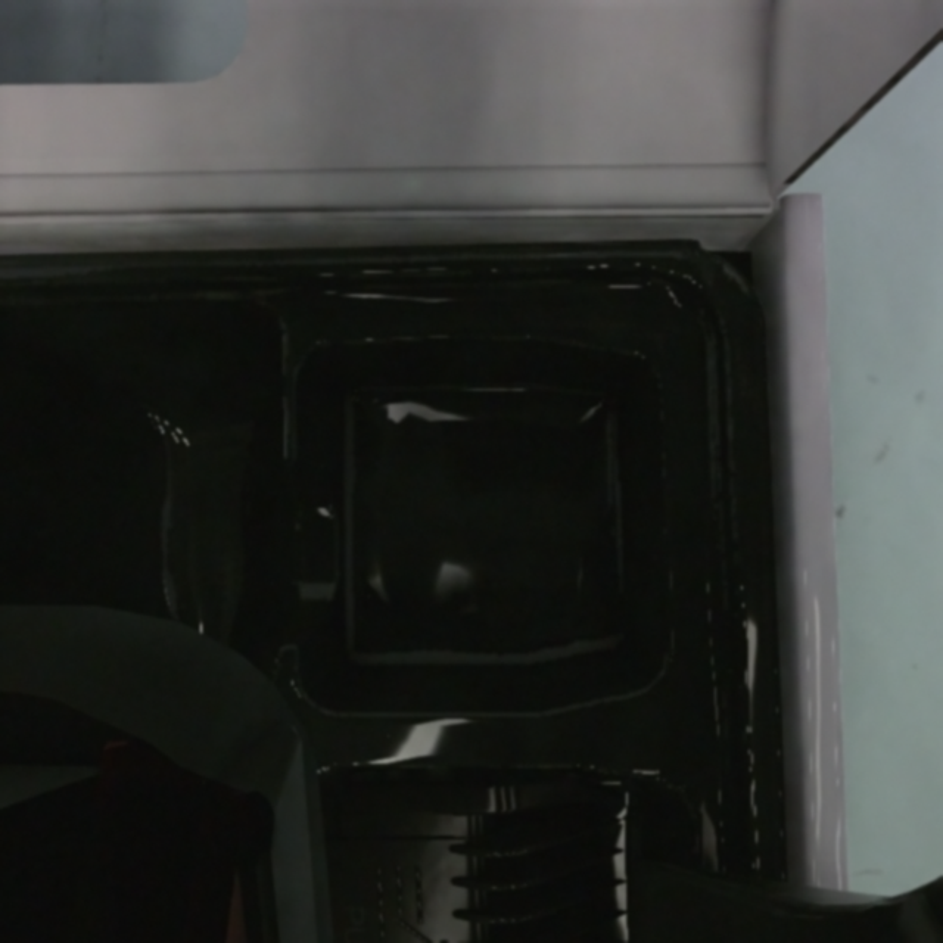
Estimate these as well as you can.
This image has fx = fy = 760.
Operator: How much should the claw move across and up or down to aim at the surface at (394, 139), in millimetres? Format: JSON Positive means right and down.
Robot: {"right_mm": -4, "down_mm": -106}
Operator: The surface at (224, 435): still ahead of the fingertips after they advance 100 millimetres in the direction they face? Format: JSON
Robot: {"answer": false}
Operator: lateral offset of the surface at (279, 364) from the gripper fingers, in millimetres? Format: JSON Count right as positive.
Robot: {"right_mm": -28}
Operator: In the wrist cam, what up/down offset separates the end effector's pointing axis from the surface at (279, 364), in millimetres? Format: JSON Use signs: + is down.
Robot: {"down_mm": -71}
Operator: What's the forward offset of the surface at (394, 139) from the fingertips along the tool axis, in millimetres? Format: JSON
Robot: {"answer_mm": 17}
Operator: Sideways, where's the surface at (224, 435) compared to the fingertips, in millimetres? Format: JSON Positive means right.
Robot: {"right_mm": -43}
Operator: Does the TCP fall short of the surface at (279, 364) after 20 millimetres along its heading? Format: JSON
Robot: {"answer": true}
